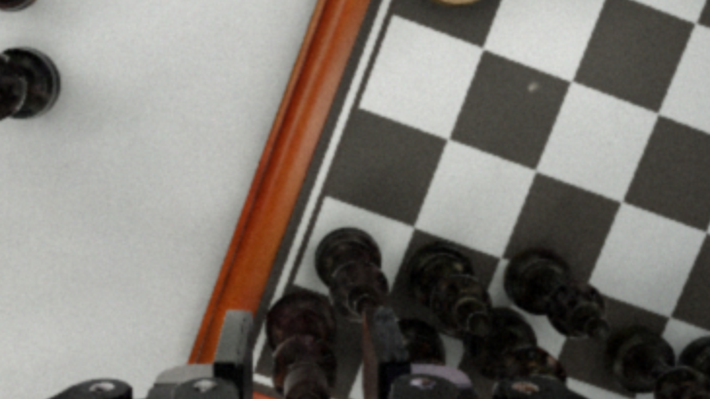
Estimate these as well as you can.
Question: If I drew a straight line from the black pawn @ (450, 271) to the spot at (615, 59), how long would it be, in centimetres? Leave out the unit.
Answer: 11.0

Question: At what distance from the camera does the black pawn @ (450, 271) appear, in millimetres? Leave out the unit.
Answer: 327

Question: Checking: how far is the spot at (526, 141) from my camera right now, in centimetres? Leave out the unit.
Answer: 33.8

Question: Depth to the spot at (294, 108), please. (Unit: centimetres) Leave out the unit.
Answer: 32.7

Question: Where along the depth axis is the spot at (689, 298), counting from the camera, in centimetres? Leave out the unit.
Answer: 35.7

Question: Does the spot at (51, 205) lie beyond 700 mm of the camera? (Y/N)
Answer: N.

